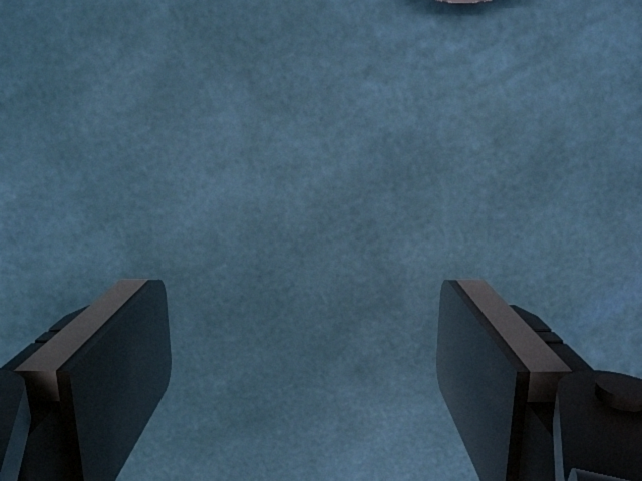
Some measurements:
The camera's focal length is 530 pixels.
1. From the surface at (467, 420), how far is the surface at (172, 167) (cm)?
That's roughly 10.5 cm.
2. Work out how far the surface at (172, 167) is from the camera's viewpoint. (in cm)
Around 14.8 cm.
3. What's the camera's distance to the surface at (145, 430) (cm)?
16.9 cm.
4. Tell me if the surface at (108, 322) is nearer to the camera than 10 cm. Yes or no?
yes
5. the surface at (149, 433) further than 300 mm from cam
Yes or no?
no
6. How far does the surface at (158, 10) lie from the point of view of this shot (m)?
It's roughly 0.138 m from the lens.
